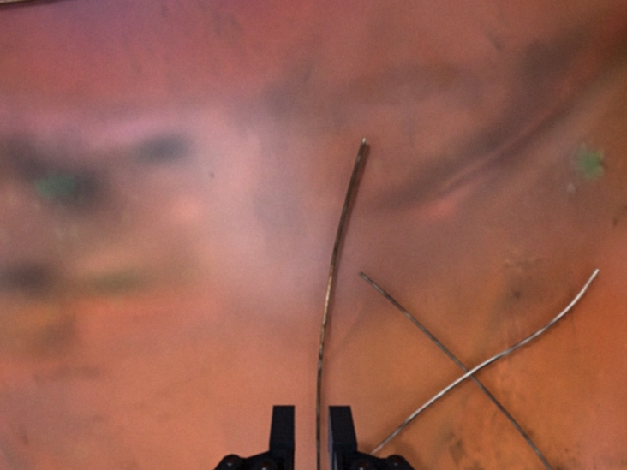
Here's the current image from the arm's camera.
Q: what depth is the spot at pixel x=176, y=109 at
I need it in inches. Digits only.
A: 7.4
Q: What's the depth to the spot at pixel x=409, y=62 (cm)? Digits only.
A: 18.7
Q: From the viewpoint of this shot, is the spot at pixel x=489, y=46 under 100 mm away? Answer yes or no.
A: no
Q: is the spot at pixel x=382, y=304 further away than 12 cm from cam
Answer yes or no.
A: yes
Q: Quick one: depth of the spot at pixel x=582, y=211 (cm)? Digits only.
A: 20.4
